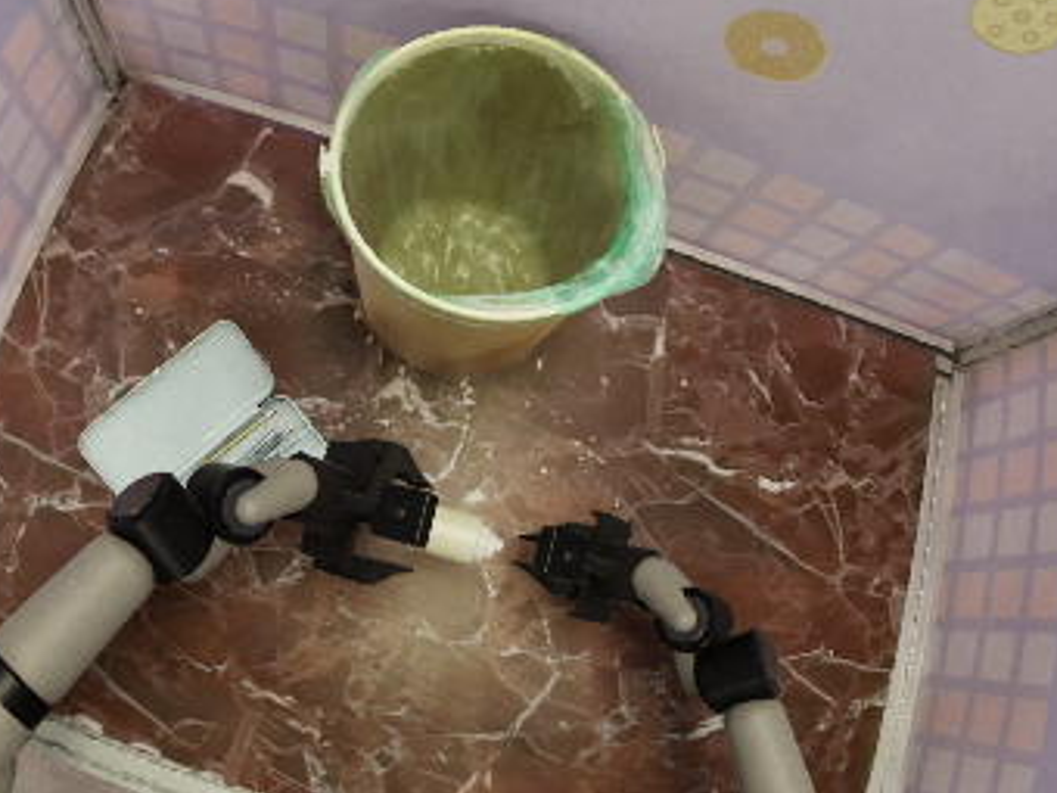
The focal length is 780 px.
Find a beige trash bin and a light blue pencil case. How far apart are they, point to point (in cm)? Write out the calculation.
Beige trash bin: pixel (427, 178), depth ≈ 79.0 cm
Light blue pencil case: pixel (216, 405), depth ≈ 70.5 cm
Difference in the image plane ≈ 30.5 cm
Depth difference = 79.0 - 70.5 = 8.5 cm
Straight-line distance = √(difference in the image plane² + depth difference²) = √(30.5² + 8.5²) = 31.7 cm
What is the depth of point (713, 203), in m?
0.87
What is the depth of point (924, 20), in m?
0.54
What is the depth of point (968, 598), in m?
0.88
